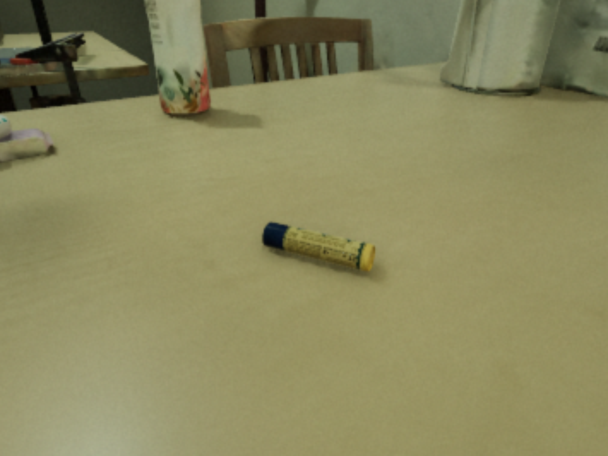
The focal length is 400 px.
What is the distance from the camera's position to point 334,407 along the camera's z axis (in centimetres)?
16.5

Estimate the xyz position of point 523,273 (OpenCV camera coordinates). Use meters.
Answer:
(0.128, 0.024, 0.232)

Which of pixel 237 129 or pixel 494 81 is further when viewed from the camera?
pixel 494 81

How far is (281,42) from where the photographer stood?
0.934 m

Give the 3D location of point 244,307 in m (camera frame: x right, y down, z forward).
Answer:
(-0.030, 0.039, 0.212)

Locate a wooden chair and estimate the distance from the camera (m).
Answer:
[285, 33], 0.932 m

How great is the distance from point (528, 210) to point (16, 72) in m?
0.769

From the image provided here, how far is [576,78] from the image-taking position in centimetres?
62.4

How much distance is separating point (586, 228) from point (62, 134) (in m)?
0.522

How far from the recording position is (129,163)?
0.380 m

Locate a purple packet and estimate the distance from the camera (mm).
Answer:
(40, 141), 393 mm

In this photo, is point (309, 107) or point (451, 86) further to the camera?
point (451, 86)

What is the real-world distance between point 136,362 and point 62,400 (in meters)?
0.028

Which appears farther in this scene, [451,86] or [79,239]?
[451,86]

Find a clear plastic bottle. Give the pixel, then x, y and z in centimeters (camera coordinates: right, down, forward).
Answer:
[172,19], at (-15.8, -25.2, 45.3)

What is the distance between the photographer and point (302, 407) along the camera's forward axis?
6.50 inches

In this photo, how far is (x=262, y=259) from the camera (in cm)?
24.7

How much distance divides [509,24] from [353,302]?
0.574m

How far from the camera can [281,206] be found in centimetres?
30.4

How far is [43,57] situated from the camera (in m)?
0.653
